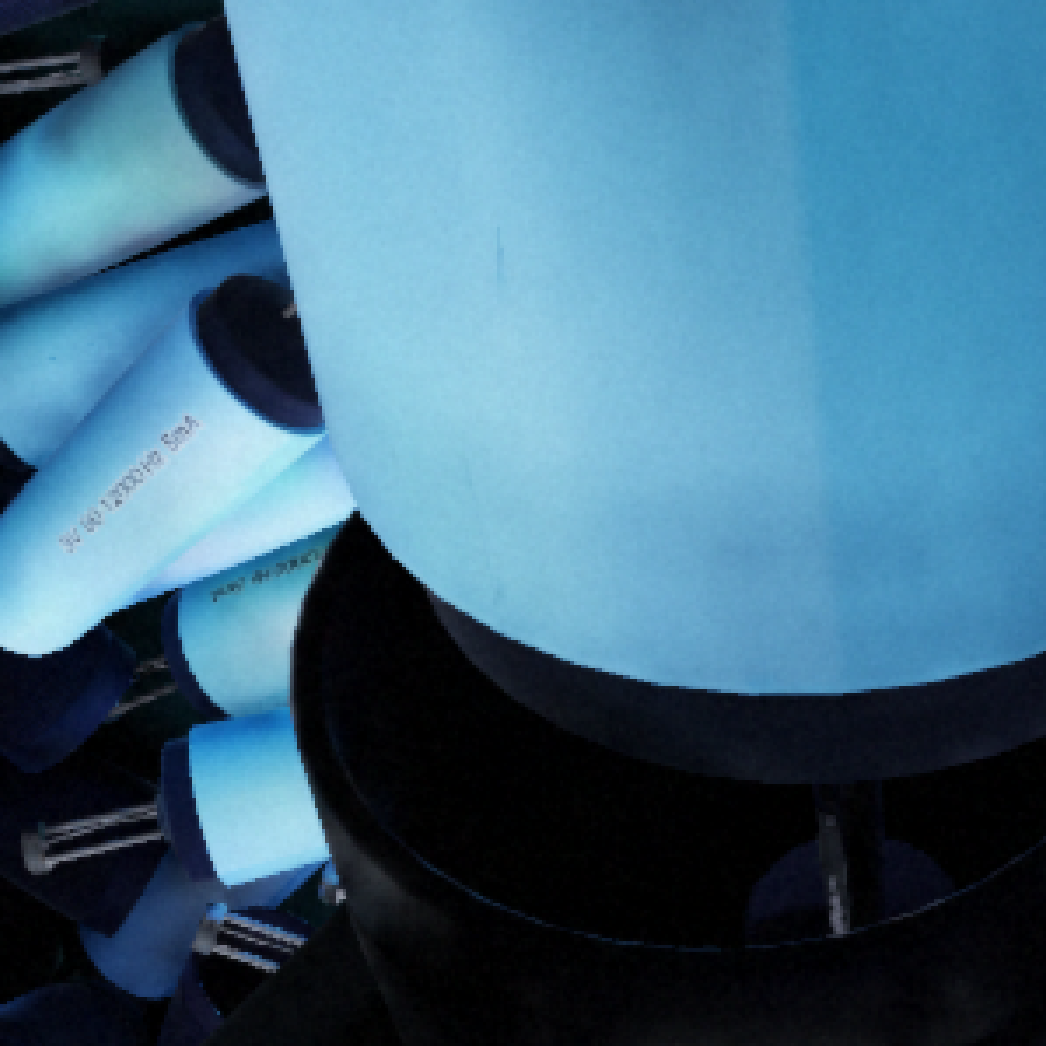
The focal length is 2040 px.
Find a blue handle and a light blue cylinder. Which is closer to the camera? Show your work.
Blue handle: at (208, 442), depth ≈ 38.0 cm
Light blue cylinder: at (264, 809), depth ≈ 43.5 cm
Compare the depths: 38.0 < 43.5
Closer: blue handle
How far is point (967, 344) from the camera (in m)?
0.054
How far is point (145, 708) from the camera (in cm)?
50.3
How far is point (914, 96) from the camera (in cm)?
4.9
